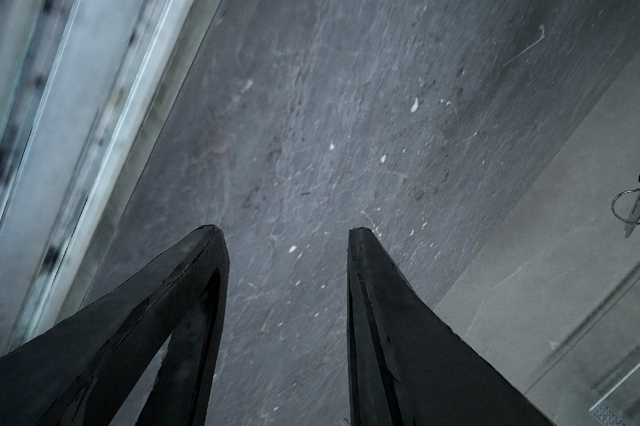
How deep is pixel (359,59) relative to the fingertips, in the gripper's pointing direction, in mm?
192 mm

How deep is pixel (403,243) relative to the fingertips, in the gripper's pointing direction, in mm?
280 mm

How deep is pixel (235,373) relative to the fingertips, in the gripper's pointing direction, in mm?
130 mm

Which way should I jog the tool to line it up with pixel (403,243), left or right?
right

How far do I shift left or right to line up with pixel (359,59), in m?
0.030 m right

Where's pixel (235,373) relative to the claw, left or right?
left

